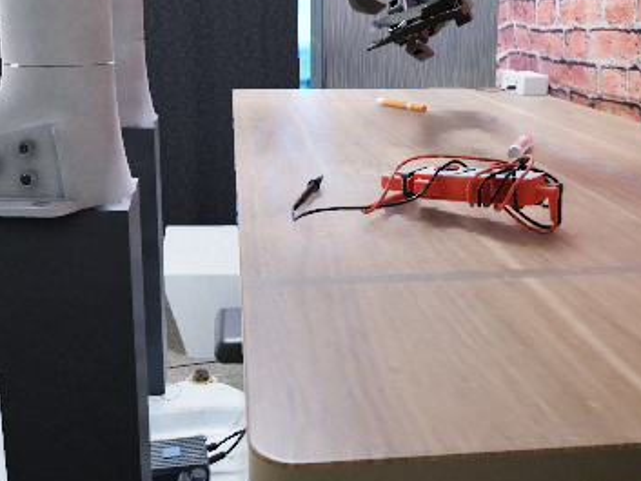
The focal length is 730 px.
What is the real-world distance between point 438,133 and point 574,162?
0.259 metres

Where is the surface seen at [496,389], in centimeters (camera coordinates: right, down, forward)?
(9.6, 8.0, 40.8)

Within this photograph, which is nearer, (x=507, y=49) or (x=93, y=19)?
(x=93, y=19)

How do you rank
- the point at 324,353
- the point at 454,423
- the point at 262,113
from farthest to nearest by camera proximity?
the point at 262,113 → the point at 324,353 → the point at 454,423

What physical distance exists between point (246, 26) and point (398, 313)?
2.440 metres

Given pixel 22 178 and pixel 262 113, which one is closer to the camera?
pixel 22 178

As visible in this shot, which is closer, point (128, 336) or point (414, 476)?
point (414, 476)

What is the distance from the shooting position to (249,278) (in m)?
0.558

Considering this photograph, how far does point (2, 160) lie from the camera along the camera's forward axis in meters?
0.711

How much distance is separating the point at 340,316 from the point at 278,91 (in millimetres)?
1261

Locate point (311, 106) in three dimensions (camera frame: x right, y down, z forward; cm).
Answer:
(-1.9, -27.2, 145.8)

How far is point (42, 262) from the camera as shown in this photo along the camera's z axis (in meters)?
0.739

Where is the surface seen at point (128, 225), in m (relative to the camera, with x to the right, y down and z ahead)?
(-0.195, -0.016, 0.742)

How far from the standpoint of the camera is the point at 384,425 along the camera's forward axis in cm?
37.3

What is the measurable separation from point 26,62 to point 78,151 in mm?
99

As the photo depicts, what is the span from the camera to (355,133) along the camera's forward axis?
3.817 ft

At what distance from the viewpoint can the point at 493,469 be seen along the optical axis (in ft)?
1.169

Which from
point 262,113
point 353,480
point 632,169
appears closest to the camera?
point 353,480

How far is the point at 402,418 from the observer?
1.244ft

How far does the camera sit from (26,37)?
68.6cm

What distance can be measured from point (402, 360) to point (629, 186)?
53.4 cm

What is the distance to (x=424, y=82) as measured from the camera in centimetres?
295.7

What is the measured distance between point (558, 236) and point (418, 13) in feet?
1.612
